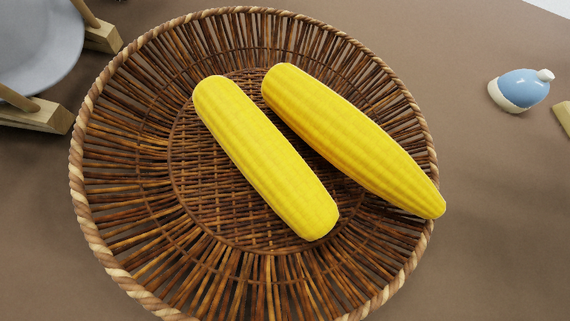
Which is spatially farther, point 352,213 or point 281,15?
point 281,15

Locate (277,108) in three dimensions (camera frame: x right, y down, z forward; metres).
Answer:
(-0.007, -0.047, 0.165)

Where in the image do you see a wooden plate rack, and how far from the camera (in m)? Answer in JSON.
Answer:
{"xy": [37, 111], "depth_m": 0.138}

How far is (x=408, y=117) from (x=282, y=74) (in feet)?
0.441

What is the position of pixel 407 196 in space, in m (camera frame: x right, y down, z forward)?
(0.086, 0.025, 0.126)

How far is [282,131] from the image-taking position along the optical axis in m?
0.188

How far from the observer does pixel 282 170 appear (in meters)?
0.125

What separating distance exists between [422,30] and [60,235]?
537mm

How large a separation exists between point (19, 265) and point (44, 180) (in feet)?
0.197

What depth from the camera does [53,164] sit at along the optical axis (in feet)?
0.483

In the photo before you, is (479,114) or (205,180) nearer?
(205,180)

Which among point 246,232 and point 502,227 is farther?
point 502,227

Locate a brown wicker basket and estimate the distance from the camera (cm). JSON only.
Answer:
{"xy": [202, 172], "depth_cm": 16.0}

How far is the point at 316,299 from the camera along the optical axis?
5.84 inches

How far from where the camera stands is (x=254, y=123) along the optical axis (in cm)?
13.3

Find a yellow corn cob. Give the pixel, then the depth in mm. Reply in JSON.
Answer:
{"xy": [280, 86], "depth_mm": 154}

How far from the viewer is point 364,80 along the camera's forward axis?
8.10 inches

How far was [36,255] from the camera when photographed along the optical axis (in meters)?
0.126

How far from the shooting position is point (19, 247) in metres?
0.126
